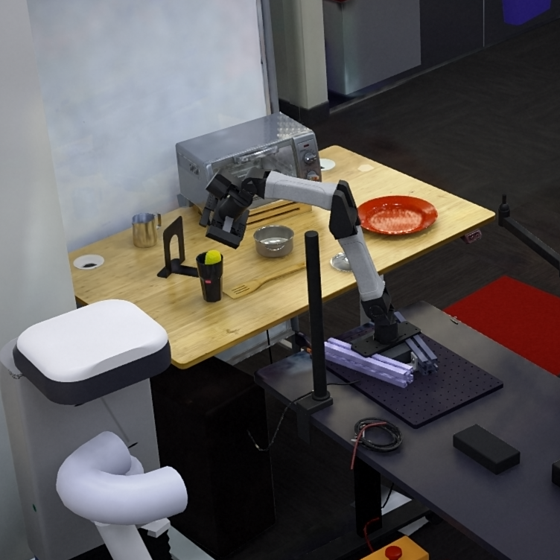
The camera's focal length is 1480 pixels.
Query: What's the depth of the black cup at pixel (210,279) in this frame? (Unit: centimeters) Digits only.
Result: 413
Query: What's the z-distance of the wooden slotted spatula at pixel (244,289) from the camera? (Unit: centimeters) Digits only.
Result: 423
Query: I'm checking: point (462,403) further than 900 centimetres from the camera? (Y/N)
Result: N
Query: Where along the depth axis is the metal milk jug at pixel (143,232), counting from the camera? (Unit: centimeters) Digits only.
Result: 446
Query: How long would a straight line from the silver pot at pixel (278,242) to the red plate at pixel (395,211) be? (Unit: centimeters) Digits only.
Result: 40
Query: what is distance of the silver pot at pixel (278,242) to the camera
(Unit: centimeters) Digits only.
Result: 447
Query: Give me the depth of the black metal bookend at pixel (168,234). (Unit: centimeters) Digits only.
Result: 428
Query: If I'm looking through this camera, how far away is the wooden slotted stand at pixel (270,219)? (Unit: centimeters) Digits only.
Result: 458
